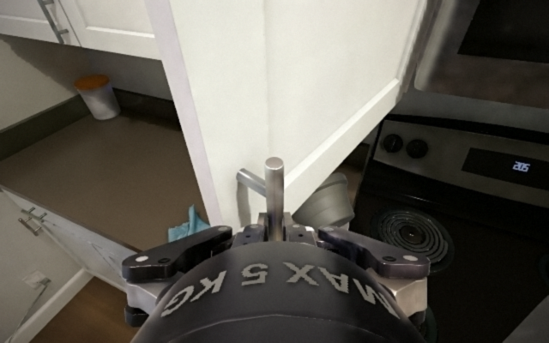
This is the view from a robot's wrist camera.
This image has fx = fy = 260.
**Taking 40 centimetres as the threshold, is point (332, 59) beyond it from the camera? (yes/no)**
No.

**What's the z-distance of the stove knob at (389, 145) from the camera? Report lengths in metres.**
0.814 metres.

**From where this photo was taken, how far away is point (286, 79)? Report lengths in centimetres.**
19.3 centimetres.

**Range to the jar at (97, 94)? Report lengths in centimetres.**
125.0 centimetres.

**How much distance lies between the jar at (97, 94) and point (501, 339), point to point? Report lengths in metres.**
1.695 metres.

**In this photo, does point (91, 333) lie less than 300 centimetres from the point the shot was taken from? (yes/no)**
Yes.

